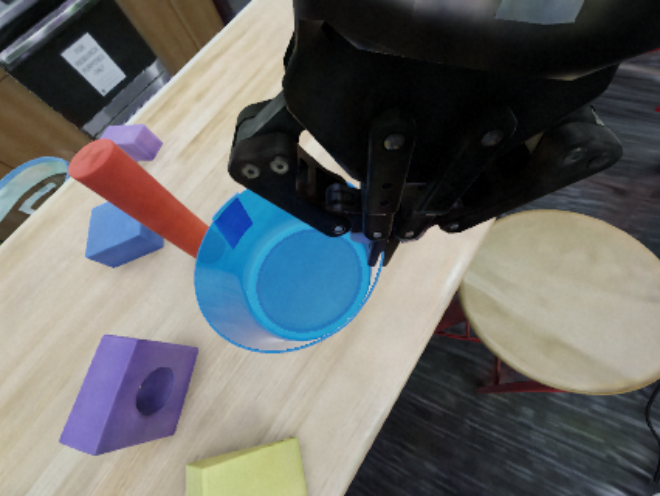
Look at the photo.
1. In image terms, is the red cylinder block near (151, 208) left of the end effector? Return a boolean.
true
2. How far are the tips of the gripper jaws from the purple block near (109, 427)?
22.1 centimeters
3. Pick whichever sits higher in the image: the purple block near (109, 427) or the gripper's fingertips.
the gripper's fingertips
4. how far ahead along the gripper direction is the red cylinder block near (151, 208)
2.8 centimeters
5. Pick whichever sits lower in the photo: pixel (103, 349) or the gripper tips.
pixel (103, 349)
